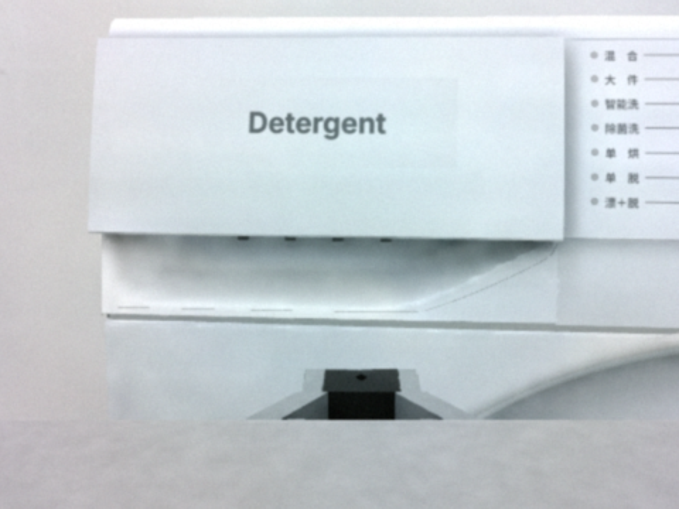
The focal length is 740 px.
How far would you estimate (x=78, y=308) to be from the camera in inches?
37.11

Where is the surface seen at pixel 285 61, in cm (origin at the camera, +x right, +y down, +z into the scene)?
(-2.3, -8.3, 31.5)

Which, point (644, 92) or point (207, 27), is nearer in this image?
point (644, 92)

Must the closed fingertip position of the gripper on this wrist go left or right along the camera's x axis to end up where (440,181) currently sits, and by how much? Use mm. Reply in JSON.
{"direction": "right", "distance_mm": 36}

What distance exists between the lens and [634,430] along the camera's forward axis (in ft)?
0.445

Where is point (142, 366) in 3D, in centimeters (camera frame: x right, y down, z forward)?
(-8.9, 5.1, 33.4)

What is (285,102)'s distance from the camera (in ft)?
1.026

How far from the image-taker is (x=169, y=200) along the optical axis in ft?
1.033

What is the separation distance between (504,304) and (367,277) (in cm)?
6.5

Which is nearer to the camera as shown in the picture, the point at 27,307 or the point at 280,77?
the point at 280,77

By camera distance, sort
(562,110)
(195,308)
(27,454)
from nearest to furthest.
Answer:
(27,454), (562,110), (195,308)

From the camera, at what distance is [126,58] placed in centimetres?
32.1

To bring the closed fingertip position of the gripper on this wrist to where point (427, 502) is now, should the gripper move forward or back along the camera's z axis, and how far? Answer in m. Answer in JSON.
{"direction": "back", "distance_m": 0.082}

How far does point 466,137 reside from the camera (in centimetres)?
30.4

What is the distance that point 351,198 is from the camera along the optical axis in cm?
30.7

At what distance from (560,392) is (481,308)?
57 millimetres

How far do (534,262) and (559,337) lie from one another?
3.4 centimetres

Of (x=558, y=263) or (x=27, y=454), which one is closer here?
(x=27, y=454)

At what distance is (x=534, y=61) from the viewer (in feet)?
1.000

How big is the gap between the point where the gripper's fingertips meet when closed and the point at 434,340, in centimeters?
12.8

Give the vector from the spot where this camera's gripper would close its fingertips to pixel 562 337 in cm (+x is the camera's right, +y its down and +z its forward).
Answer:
(9.0, -0.1, 11.8)

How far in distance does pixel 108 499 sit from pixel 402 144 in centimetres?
21.7

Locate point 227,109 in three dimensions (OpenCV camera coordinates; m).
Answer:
(-0.048, -0.062, 0.315)

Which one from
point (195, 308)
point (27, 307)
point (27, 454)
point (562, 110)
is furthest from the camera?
point (27, 307)

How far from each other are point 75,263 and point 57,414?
0.205m

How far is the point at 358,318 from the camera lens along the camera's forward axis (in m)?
0.322

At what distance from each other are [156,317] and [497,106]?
17.5 cm
